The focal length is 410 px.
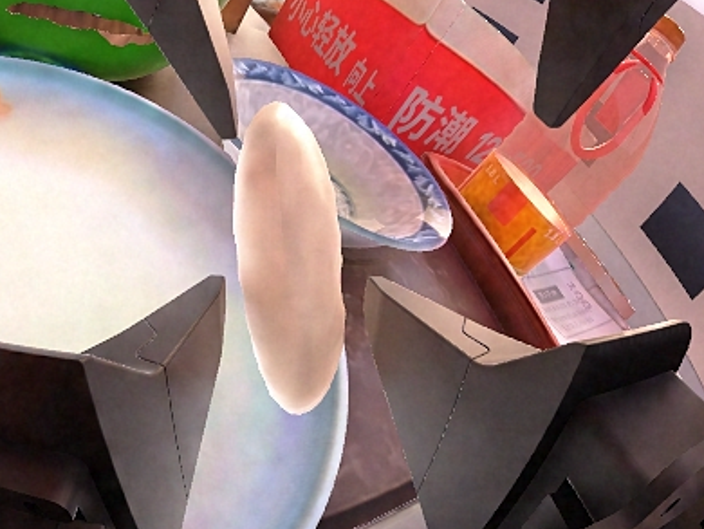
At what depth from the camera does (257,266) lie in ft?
0.289

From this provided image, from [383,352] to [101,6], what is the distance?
20.7cm

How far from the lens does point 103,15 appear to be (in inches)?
6.18

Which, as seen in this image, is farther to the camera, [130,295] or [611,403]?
[130,295]

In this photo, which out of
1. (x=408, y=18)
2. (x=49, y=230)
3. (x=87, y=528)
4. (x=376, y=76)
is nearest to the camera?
(x=87, y=528)

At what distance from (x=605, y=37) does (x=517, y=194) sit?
0.272 metres

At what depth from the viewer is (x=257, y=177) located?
3.32 inches

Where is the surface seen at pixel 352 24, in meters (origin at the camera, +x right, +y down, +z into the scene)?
(0.009, -0.234, 0.361)

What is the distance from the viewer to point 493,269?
0.331 m

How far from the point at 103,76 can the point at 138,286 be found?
14.9 cm

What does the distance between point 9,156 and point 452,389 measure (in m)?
0.199

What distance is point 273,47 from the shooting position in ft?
1.578

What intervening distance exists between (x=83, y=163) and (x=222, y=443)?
0.146 meters

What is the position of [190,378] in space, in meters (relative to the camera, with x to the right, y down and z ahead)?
(-0.028, 0.021, 0.069)

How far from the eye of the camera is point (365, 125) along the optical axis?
0.312 metres

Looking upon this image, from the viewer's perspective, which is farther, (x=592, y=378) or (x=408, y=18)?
(x=408, y=18)

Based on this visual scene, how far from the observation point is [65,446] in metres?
0.036

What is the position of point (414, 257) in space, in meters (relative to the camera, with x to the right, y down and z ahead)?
(0.048, -0.005, 0.317)

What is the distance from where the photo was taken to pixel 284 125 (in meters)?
0.091

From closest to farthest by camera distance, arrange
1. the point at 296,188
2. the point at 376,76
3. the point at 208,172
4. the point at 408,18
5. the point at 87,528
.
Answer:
the point at 87,528
the point at 296,188
the point at 208,172
the point at 408,18
the point at 376,76

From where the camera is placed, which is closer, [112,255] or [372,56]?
[112,255]

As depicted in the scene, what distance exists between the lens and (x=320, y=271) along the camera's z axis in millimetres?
91

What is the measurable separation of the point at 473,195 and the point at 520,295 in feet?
0.374
